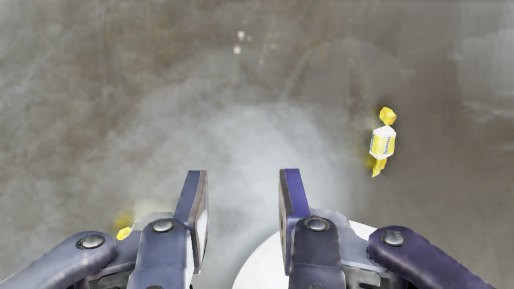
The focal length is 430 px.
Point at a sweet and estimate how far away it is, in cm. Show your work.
Position in the image: (382, 138)
Edges: (378, 174), (387, 107)
Size in the image = √((387 - 378)² + (174 - 107)²) = 68 px
Physical size ≈ 5.0 cm
Distance = focal length × physical size / size in the image = 430 × 5.0 / 68 = 31.6 cm
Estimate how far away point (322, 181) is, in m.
0.31
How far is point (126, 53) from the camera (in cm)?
21.8
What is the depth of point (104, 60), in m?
0.21
